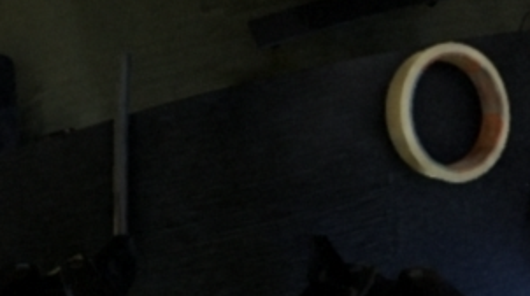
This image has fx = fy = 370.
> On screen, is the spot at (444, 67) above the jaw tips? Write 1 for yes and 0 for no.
1
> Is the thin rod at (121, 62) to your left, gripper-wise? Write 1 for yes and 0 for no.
1
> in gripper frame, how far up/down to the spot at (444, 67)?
10 cm up
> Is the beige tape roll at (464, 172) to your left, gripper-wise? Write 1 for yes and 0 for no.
0
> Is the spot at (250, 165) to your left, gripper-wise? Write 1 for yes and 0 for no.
0
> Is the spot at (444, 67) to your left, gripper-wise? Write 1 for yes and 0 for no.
0
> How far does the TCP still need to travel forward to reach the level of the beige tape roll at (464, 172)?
~5 cm
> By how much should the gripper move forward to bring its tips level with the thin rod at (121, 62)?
~7 cm
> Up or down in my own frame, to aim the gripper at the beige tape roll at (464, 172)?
up
